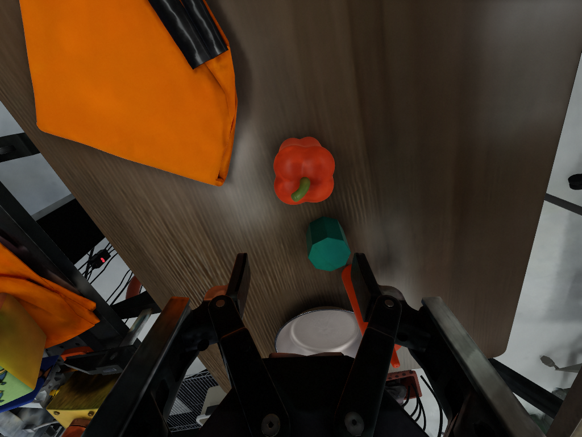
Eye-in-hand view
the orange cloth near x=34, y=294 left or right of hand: left
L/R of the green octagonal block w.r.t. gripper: right
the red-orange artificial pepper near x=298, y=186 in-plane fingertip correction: 0.1 in to the left, 1.5 in up
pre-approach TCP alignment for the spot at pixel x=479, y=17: 5.0 in to the right, 5.7 in up
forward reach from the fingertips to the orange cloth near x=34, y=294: 2.5 in
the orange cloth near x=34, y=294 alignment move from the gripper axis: 11.6 in to the left, 4.1 in down
